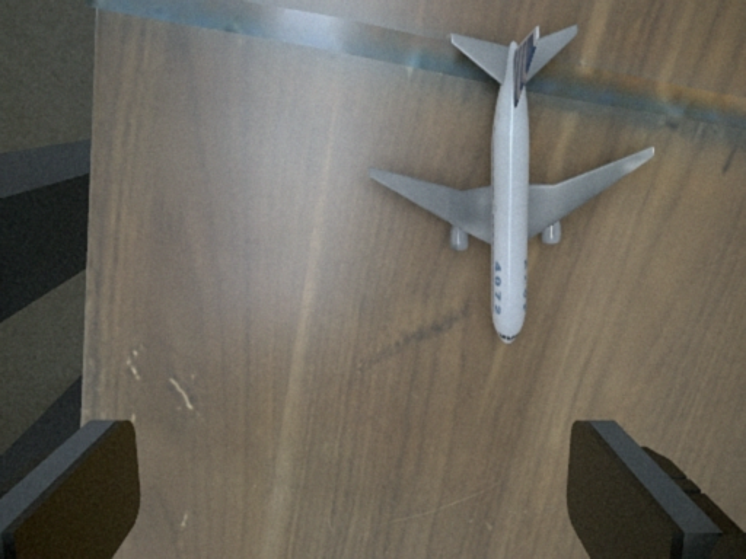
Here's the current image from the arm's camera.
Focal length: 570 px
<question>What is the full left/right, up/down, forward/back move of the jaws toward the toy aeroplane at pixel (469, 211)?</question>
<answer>Using the gripper's own axes, the move from the fingertips to the toy aeroplane is 1.9 inches right, 1.5 inches up and 6.2 inches forward.</answer>
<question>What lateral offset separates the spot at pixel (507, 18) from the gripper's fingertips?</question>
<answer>Relative to the jaws, the side-to-side position of the spot at pixel (507, 18) is 2.5 inches right.</answer>
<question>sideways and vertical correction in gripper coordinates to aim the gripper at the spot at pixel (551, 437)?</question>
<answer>To line the gripper up with the spot at pixel (551, 437) in its own frame, it should move 4.1 inches right and 3.6 inches down.</answer>
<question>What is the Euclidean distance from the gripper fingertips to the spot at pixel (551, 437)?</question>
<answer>The distance from the fingertips to the spot at pixel (551, 437) is 9.2 inches.</answer>
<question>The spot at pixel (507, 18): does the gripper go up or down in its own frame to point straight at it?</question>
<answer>For pointing at the spot at pixel (507, 18), the required vertical shift in gripper coordinates is up.</answer>
